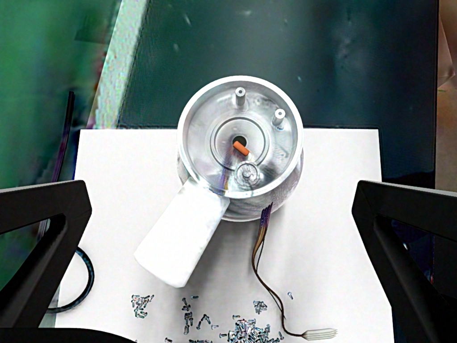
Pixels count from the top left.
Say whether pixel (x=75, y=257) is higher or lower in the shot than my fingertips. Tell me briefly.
Pixel (x=75, y=257) is lower in the shot.

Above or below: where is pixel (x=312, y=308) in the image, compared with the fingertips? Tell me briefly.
In the image, pixel (x=312, y=308) is below the fingertips.

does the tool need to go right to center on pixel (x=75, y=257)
No

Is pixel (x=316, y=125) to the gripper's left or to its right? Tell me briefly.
Relative to the gripper, pixel (x=316, y=125) is on the right.

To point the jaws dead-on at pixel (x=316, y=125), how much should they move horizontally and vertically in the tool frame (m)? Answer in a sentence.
The gripper should go 0.105 meters to the right and 0.031 meters down.

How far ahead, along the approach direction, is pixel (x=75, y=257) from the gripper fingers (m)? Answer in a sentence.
Depth-wise, along the approach, pixel (x=75, y=257) lies in front of the fingers by 0.132 meters.

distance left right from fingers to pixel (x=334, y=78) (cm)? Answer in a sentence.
I need to move sideways to line up with pixel (x=334, y=78), and the move is 13.1 centimeters to the right.

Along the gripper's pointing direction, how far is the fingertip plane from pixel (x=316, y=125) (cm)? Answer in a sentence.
Measured along the approach axis, the fingertips are short of pixel (x=316, y=125) by 21.5 centimeters.

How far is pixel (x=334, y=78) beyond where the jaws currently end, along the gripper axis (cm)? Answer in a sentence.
The axial distance from the jaws to pixel (x=334, y=78) is 25.0 centimeters.

